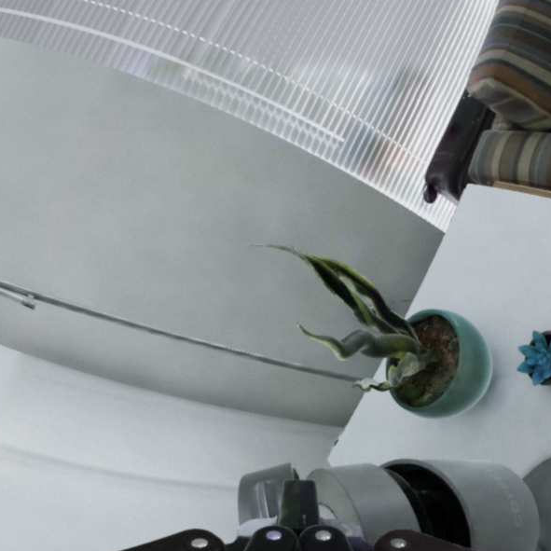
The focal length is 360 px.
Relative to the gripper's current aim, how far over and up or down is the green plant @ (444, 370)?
174 millimeters right, 10 millimeters up.

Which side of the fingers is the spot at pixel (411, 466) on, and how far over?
65 millimeters right.

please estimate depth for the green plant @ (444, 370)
409 millimeters.

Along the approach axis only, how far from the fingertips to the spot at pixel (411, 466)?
68 millimeters.

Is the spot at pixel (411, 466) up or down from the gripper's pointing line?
Down.

